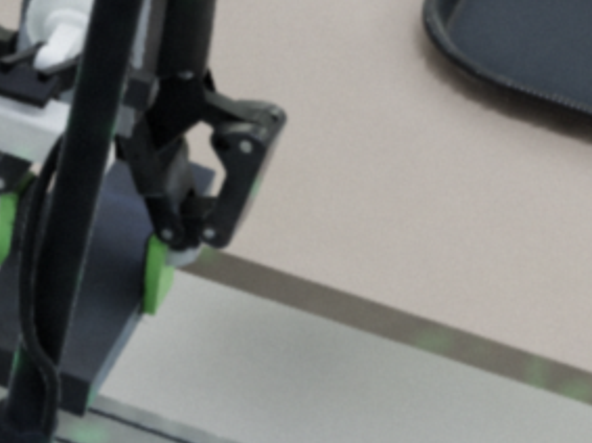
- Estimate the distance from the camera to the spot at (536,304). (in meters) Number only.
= 1.45
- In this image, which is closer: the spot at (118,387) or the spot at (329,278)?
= spot at (329,278)
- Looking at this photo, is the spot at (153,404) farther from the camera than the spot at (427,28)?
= Yes.
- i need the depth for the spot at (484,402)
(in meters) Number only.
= 2.88
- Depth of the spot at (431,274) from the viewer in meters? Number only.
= 1.46
